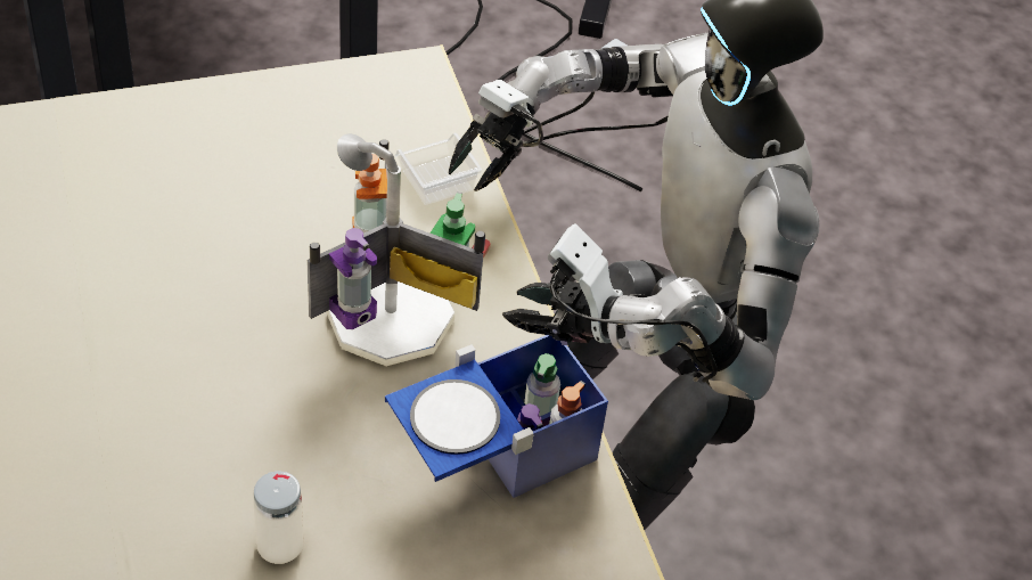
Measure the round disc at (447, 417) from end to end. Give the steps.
Physical size ≈ 10.3 cm
Edges: (410, 417), (499, 417)
Size in the image = 499 - 410 = 89 px
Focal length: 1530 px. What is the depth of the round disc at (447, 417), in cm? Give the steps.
Depth = focal length · physical size / size in the image = 1530 · 10.3 / 89 = 177.1 cm
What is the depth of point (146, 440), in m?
1.86
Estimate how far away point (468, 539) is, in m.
1.79
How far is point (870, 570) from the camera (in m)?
2.72
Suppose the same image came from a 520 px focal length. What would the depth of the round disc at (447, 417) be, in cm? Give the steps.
Depth = focal length · physical size / size in the image = 520 · 10.3 / 89 = 60.2 cm
